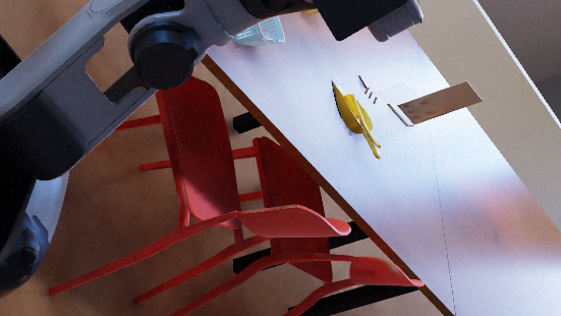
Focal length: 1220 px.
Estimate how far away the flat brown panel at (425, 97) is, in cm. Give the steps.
Real size: about 27.8 cm
Opposite edges: (391, 110), (468, 82)
Apparent size = sqrt((468 - 391)^2 + (110 - 82)^2) = 82 px
Depth = focal length * real size / apparent size = 1220 * 27.8 / 82 = 413.6 cm
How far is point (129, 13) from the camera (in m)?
2.683
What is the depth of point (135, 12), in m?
2.685
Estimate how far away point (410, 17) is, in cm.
272.2
